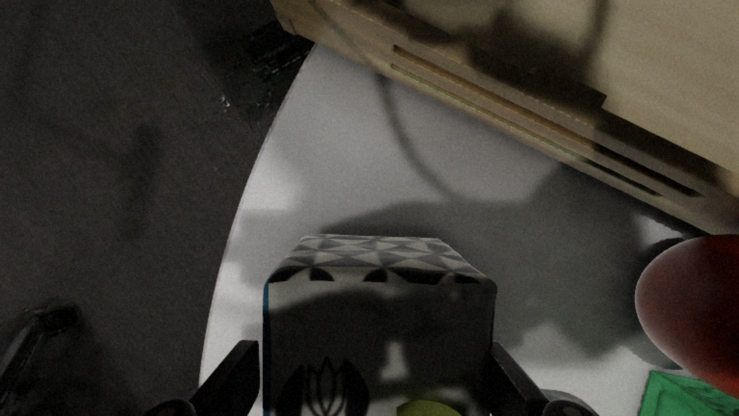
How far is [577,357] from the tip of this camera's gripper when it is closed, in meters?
0.14

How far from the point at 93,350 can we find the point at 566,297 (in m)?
1.28

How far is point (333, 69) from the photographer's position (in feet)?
0.60

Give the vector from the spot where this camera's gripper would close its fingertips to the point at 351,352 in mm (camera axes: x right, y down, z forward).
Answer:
(-6, -9, -27)

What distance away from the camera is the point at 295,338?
10.6 cm

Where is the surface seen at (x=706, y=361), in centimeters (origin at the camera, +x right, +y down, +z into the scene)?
(14.3, 6.5, 13.4)

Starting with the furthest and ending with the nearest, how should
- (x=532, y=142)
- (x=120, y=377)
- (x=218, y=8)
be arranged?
1. (x=120, y=377)
2. (x=218, y=8)
3. (x=532, y=142)

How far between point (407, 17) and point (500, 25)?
0.257 feet

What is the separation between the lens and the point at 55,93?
3.016 feet

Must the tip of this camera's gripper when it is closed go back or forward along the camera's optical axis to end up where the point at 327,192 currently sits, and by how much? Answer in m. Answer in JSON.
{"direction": "forward", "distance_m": 0.051}

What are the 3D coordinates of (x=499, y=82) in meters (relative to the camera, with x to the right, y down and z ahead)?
(0.053, -0.051, 0.129)

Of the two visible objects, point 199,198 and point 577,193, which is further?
point 199,198

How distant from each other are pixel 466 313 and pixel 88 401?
4.441 feet

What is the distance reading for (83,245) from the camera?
0.94 m

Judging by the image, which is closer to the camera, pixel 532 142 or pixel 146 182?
pixel 532 142

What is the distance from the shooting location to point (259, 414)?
0.638 ft

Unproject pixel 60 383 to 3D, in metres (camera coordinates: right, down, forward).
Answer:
(-0.940, 0.534, 0.966)

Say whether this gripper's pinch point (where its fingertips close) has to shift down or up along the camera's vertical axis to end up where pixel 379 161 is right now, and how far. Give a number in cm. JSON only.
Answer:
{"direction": "up", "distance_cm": 8.5}

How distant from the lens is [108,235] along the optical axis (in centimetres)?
93.9

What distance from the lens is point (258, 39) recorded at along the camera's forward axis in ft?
2.59

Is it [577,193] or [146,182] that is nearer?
[577,193]

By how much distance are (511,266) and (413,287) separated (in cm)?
10.6

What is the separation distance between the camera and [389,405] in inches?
4.32

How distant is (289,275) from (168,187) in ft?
3.28

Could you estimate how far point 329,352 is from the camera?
0.353ft

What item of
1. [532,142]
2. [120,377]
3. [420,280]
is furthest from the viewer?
[120,377]

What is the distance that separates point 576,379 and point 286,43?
867 mm
